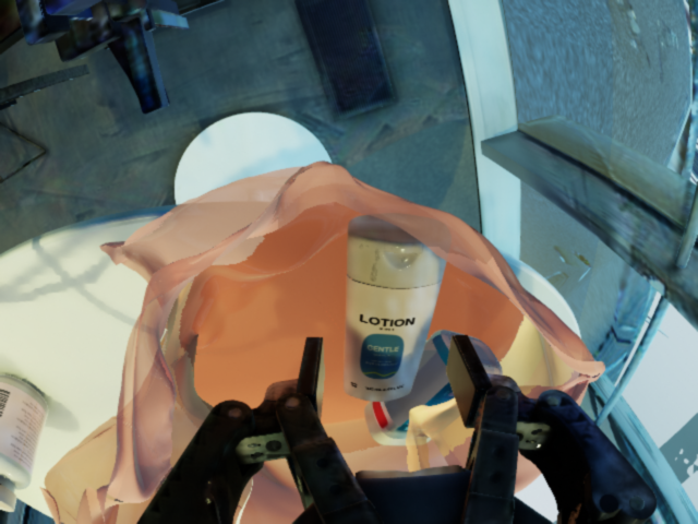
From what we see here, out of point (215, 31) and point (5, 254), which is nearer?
point (5, 254)

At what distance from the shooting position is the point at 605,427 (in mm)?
1117

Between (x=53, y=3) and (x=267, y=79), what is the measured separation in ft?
3.433

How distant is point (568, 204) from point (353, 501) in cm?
107.1

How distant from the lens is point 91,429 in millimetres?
225

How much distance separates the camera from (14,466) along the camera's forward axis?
132 mm

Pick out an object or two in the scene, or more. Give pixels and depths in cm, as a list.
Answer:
- white lotion bottle (380,348): 18.1 cm

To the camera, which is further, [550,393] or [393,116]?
[393,116]

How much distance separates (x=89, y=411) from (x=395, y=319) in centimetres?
24.6

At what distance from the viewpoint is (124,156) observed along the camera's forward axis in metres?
1.036

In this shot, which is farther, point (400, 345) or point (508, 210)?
point (508, 210)

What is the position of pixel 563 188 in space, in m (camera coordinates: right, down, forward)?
(0.645, -0.222, 0.924)

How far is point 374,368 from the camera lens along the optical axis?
19.1 centimetres

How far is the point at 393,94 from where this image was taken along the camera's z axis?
3.731ft

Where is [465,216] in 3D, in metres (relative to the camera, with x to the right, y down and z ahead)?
(0.513, -0.200, 1.510)

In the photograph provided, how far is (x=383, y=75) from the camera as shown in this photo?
1.092 meters

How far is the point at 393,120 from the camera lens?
1.196 m

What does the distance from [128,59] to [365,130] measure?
42.19 inches
